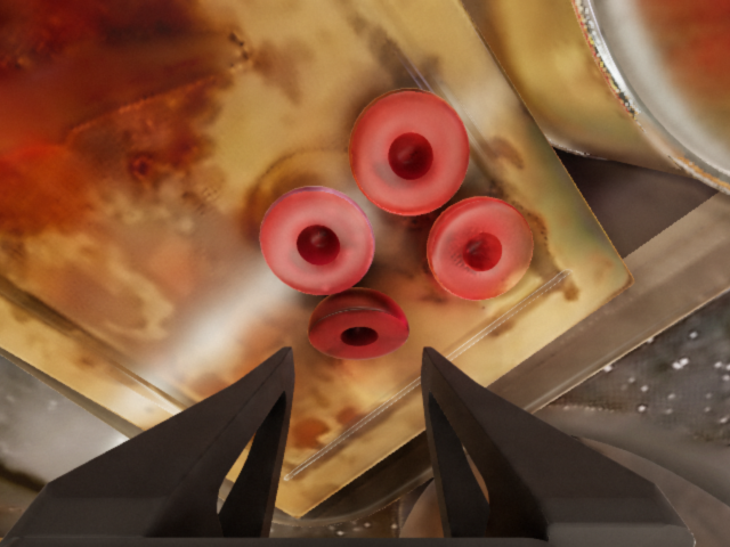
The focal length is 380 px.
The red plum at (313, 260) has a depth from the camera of 0.121 metres.
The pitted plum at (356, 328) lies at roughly 0.139 metres from the camera.
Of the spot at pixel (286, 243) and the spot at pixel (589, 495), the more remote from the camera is the spot at pixel (286, 243).
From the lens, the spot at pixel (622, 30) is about 0.068 metres away.
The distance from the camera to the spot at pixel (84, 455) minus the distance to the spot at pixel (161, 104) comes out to 0.092 metres.
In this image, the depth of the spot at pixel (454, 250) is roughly 0.121 metres.
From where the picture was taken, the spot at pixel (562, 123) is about 0.116 metres away.
